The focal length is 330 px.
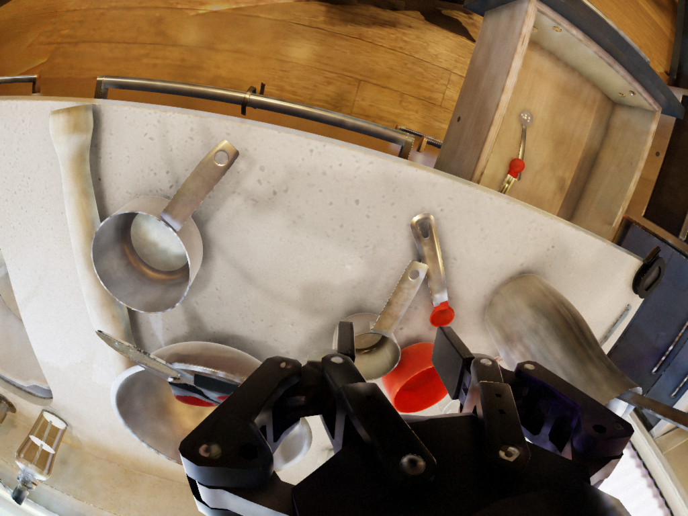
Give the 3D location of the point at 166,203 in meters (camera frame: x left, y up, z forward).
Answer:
(0.130, 0.040, 0.215)

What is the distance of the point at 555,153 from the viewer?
38.9 cm

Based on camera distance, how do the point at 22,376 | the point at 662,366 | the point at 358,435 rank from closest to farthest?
the point at 358,435, the point at 22,376, the point at 662,366

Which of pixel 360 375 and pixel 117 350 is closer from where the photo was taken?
pixel 360 375

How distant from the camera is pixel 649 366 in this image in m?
0.980

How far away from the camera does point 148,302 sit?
235 millimetres

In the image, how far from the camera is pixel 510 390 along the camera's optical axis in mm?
93

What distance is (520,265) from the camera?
0.945ft

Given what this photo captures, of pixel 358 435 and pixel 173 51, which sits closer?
pixel 358 435

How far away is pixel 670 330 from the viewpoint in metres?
0.910

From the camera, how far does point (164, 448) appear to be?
0.286 m

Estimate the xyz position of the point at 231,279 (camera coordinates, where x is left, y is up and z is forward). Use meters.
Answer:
(0.096, -0.018, 0.269)

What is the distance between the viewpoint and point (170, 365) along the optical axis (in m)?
0.207

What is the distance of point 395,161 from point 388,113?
93.4 cm

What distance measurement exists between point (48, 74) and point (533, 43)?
1593 mm

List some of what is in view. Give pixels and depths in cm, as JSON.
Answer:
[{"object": "measuring spoon", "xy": [437, 271], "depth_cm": 26.9}, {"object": "black lid", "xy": [652, 265], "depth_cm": 29.3}, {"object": "steel measuring cup", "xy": [144, 241], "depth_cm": 24.4}]

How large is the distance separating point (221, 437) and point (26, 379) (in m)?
0.623

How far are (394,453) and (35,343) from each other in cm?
48.5
